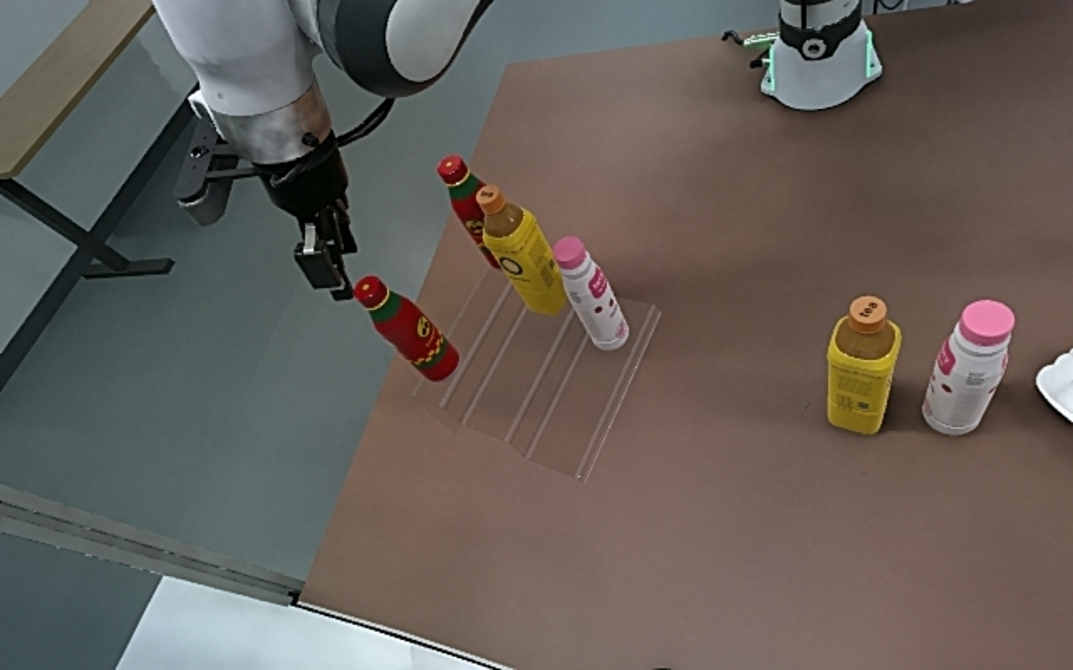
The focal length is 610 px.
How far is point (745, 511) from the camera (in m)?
0.74
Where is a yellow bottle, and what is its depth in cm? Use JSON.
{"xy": [864, 357], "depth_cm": 60.5}
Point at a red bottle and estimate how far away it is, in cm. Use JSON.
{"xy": [411, 322], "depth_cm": 74.4}
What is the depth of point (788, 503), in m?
0.73
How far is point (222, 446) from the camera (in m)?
2.18
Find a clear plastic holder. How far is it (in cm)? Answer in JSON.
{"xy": [517, 389], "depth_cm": 86.1}
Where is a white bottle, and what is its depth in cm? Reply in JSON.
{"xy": [606, 319], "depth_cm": 84.1}
